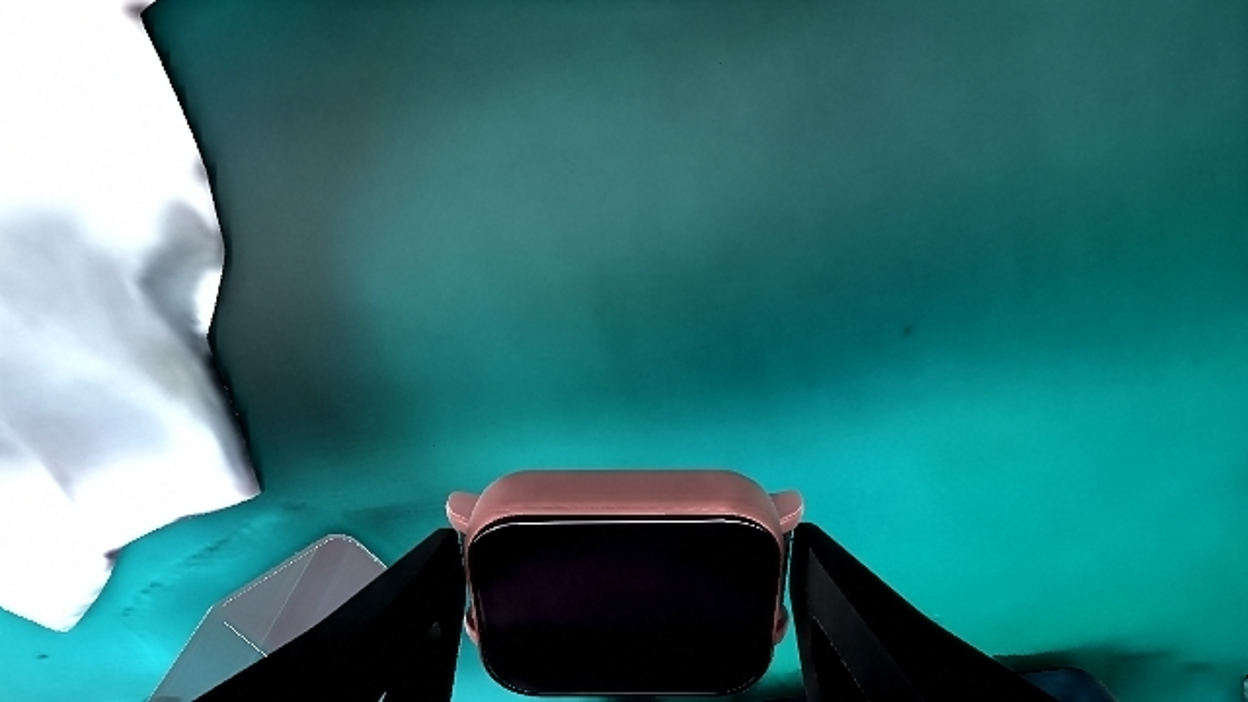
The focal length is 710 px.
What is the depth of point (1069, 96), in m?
0.14
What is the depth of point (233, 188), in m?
0.15
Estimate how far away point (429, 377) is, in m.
0.18
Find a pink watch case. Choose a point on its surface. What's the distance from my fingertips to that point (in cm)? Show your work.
Where the fingertips would meet: pixel (625, 553), depth ≈ 11.7 cm
Pink watch case: pixel (566, 550), depth ≈ 10.0 cm
Forward = object depth - fingertip depth = 10.0 - 11.7 = -1.7 cm
Right of the fingertips ≈ -0.8 cm
Down from the fingertips ≈ -0.5 cm
Total distance = √(forward² + right² + down²) = √((-1.7)² + (-0.8)² + (-0.5)²) = 1.9 cm
